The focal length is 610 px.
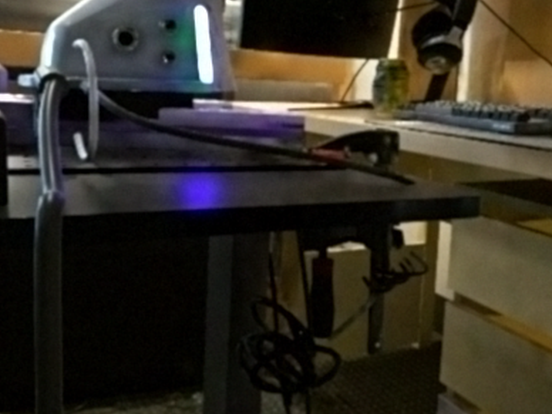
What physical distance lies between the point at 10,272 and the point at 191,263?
1.434ft

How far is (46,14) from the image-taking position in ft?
6.42

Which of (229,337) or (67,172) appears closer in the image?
(67,172)

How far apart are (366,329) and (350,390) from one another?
0.749 ft

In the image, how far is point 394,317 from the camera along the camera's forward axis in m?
1.93

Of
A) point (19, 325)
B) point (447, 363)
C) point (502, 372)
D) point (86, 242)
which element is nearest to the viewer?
point (86, 242)

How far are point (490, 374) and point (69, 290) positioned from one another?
1.02m

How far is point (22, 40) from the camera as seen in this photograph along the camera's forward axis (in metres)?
1.93

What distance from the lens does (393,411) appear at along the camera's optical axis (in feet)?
5.32

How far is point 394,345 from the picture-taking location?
6.417ft

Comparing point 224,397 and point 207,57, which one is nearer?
point 207,57

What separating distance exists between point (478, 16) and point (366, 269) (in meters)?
0.88

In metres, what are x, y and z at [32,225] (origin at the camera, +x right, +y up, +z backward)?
(-0.136, -0.010, -0.345)

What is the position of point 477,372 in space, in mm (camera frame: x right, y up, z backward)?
(337, -274, -1028)

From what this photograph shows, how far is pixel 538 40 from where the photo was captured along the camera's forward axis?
1610mm

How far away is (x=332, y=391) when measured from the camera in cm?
170.9

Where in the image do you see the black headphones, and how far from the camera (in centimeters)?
(434, 37), 129.1 centimeters

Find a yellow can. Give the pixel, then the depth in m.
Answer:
(390, 93), 1.182 m

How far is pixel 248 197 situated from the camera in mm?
433
